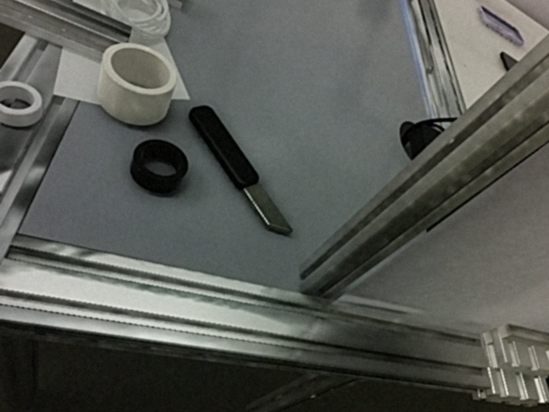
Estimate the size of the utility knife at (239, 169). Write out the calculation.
Real span ~ 15.0 cm
Edge pixels: (195, 106), (282, 232)
Span in pixels = sqrt((282 - 195)**2 + (232 - 106)**2) = 153 px
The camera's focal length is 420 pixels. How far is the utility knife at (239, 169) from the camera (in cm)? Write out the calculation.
Depth = focal length * real span / span in pixels = 420 * 15.0 / 153 = 41.2 cm
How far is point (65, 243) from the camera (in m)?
0.29
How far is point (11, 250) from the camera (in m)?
0.28
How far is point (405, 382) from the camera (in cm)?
39.7
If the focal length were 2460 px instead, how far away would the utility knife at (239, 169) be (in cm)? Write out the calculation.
Depth = focal length * real span / span in pixels = 2460 * 15.0 / 153 = 241.2 cm
